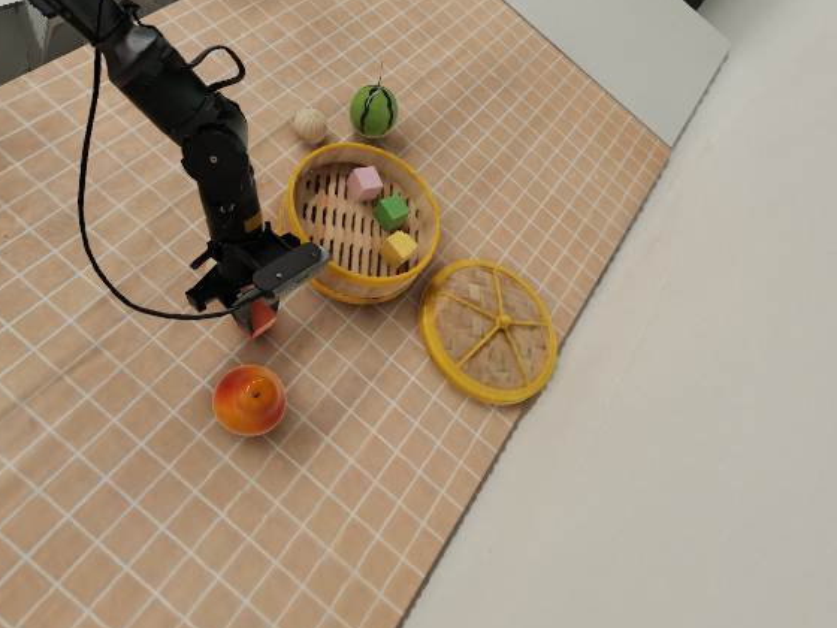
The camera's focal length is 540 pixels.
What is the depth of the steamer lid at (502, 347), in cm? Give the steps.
True span ~ 22.2 cm
Edges: (432, 278), (542, 387)
Span in the image = sqrt((542 - 432)**2 + (387 - 278)**2) = 155 px
Distance from the camera = focal length * true span / span in the image = 540 * 22.2 / 155 = 77.3 cm
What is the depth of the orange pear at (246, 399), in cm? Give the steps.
True span ~ 8.0 cm
Edges: (212, 399), (286, 399)
Span in the image = 286 - 212 = 74 px
Distance from the camera = focal length * true span / span in the image = 540 * 8.0 / 74 = 58.4 cm
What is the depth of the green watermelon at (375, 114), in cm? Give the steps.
True span ~ 7.4 cm
Edges: (360, 89), (386, 133)
Span in the image = sqrt((386 - 360)**2 + (133 - 89)**2) = 51 px
Distance from the camera = focal length * true span / span in the image = 540 * 7.4 / 51 = 78.4 cm
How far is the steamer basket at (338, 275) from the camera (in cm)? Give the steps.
True span ~ 21.2 cm
Edges: (287, 188), (430, 260)
Span in the image = sqrt((430 - 287)**2 + (260 - 188)**2) = 160 px
Distance from the camera = focal length * true span / span in the image = 540 * 21.2 / 160 = 71.5 cm
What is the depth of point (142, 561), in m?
0.550
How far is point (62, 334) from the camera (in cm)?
60.4
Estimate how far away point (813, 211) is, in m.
0.537
